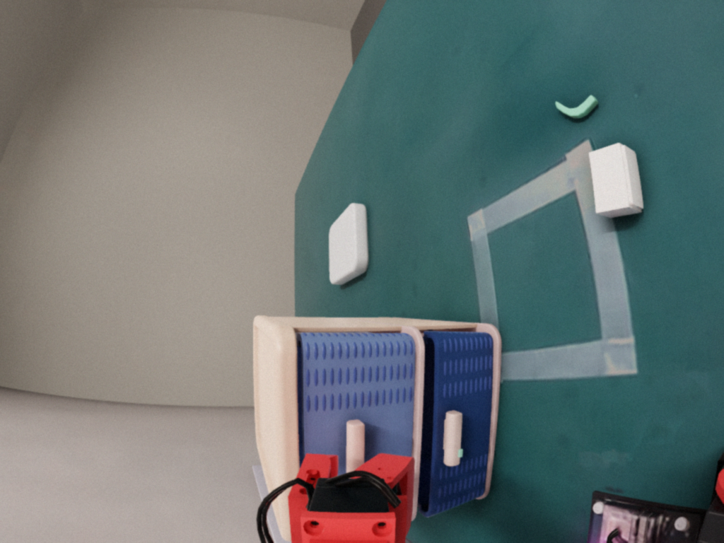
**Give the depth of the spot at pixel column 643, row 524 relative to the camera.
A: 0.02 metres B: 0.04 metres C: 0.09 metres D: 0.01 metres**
C

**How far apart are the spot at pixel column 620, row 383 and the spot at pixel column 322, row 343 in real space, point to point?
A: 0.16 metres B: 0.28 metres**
A

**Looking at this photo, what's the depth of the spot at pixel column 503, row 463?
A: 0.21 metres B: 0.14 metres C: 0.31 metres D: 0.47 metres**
A

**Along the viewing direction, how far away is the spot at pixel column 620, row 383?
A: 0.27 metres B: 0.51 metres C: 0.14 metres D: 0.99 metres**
C

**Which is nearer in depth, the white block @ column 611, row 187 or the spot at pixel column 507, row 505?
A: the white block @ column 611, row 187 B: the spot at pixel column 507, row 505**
A

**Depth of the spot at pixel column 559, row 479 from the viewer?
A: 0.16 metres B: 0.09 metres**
A

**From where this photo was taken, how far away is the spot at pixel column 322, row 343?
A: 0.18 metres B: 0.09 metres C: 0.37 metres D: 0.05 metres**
A

